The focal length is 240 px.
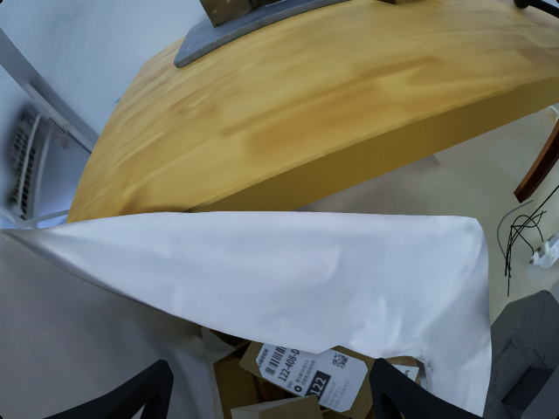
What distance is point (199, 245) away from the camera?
0.555ft

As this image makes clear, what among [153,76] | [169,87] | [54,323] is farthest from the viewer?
[153,76]

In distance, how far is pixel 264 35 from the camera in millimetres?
337

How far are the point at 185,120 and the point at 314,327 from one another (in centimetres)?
27.0

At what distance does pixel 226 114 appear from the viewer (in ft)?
0.749

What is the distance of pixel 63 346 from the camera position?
0.109 metres

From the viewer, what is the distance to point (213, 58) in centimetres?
35.6

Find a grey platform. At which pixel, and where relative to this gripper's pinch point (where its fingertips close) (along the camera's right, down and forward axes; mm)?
(203, 41), offset (-158, -427, 321)

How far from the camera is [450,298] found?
0.229 m

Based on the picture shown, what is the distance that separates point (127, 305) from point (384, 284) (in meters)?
0.296

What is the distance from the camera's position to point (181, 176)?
203 millimetres

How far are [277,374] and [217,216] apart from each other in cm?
20.0

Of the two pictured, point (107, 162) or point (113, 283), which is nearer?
point (113, 283)

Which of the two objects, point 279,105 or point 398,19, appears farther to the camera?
point 398,19

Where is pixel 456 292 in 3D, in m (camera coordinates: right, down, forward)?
(0.218, 0.103, 0.226)

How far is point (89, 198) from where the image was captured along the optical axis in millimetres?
272

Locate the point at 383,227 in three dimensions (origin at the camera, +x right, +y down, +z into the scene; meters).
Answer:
(0.097, 0.017, 0.210)

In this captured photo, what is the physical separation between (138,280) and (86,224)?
0.061 metres
